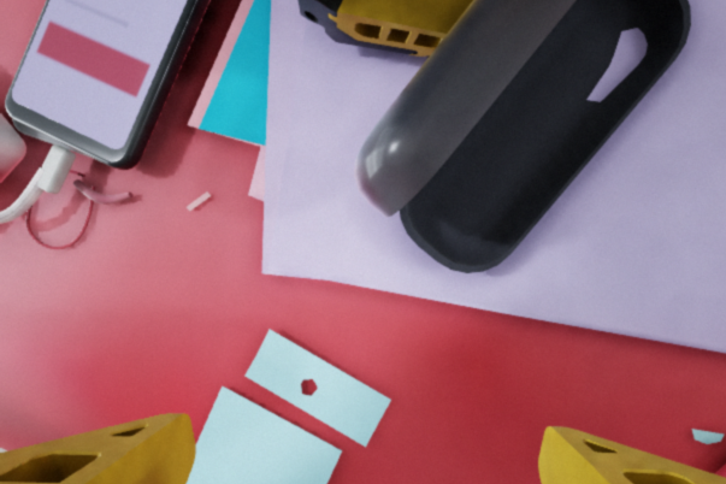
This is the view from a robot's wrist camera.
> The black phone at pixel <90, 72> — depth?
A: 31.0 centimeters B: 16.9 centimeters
B
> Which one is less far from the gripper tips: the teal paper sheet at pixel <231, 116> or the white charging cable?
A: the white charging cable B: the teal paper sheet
B
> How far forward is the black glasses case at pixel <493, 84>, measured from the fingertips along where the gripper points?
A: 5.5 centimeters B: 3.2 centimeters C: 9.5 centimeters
B
